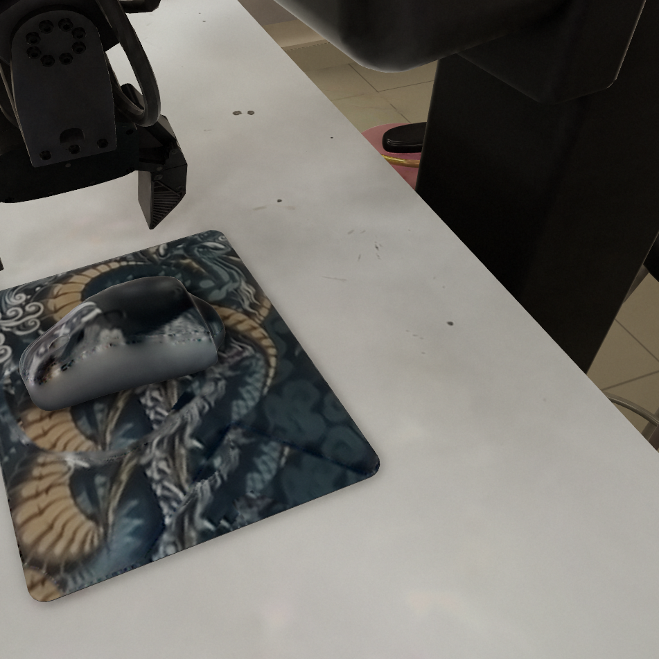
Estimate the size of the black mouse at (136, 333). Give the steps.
Real size ≈ 12.1 cm
Edges: (19, 365), (216, 312)
Size in pixels = √((216 − 19)² + (365 − 312)²) = 204 px
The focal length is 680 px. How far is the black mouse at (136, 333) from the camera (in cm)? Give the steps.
Depth = focal length × real size ÷ size in pixels = 680 × 12.1 ÷ 204 = 40.3 cm
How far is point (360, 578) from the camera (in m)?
0.319
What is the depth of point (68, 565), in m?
0.325
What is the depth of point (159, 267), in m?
0.475
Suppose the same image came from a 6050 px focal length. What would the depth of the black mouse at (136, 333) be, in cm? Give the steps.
Depth = focal length × real size ÷ size in pixels = 6050 × 12.1 ÷ 204 = 358.8 cm
